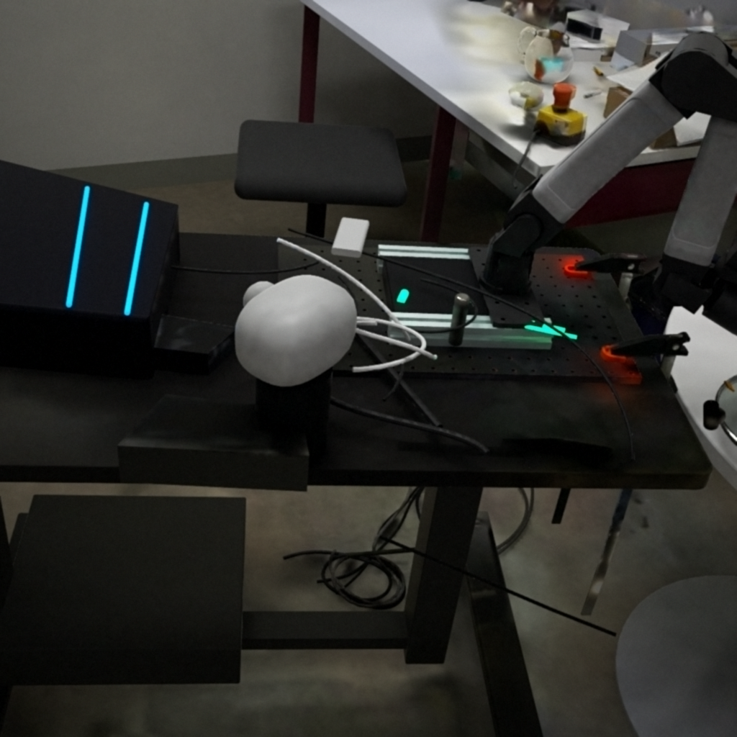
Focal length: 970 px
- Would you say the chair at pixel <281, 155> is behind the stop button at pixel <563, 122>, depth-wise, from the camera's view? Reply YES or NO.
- YES.
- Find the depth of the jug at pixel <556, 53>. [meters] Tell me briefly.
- About 2.33m from the camera.
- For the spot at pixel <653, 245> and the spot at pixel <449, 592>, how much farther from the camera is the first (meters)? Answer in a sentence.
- My estimate is 1.34m.
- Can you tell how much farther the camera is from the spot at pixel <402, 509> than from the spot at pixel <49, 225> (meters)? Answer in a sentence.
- The spot at pixel <402, 509> sits 0.92m further back.
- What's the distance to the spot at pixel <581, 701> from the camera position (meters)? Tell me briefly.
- About 1.80m.
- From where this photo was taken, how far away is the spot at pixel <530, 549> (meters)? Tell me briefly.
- Around 2.10m.
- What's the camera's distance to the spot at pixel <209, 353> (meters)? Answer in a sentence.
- The spot at pixel <209, 353> sits about 1.14m away.
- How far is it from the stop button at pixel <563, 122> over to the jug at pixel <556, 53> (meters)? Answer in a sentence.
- I get 0.38m.
